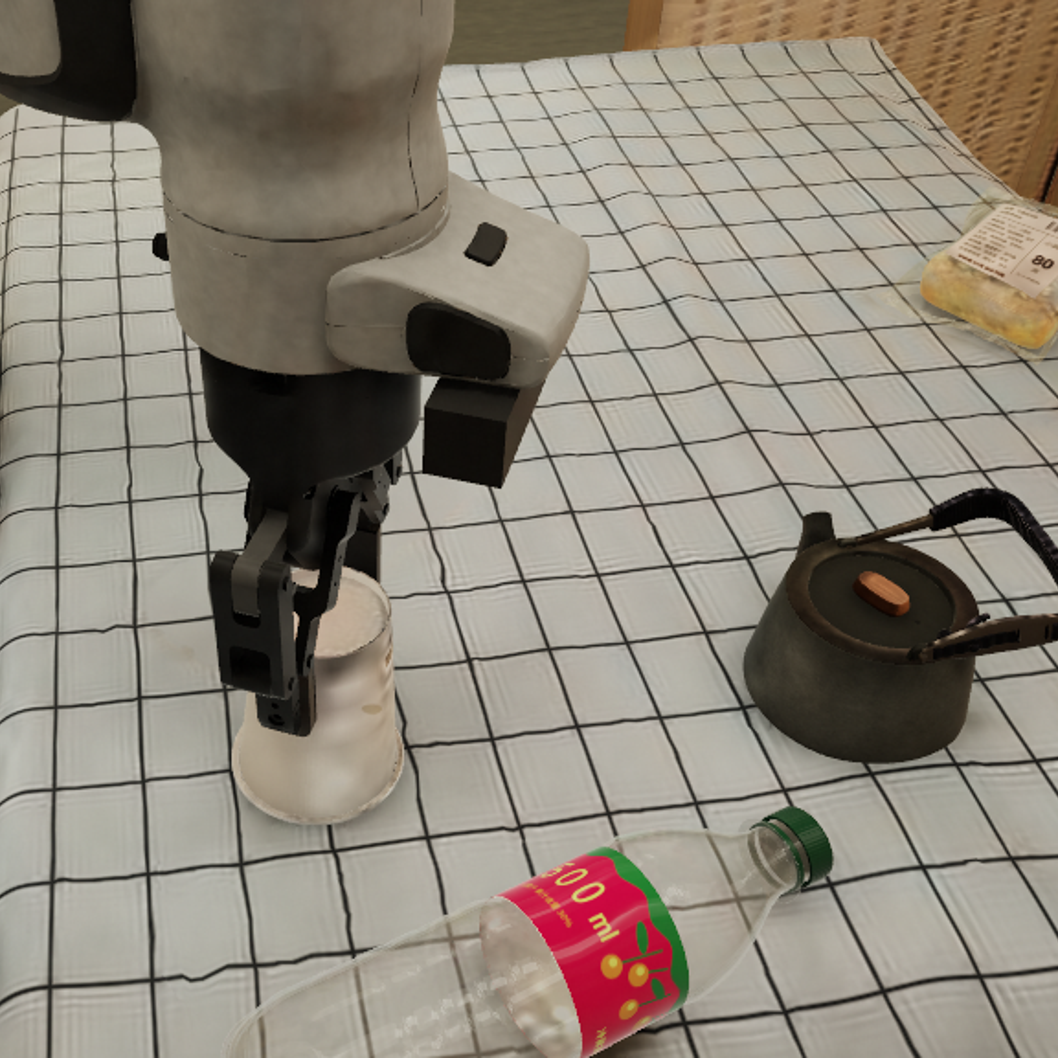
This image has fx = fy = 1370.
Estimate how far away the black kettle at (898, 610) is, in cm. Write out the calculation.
Actual span ≈ 14.3 cm
Edges: (771, 722), (1022, 502)
Span in pixels = sqrt((1022 - 771)^2 + (722 - 502)^2) = 334 px
Distance = focal length * actual span / span in pixels = 1370 * 14.3 / 334 = 58.7 cm
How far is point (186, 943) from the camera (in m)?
0.526
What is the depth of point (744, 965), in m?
0.515
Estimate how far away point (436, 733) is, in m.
0.604
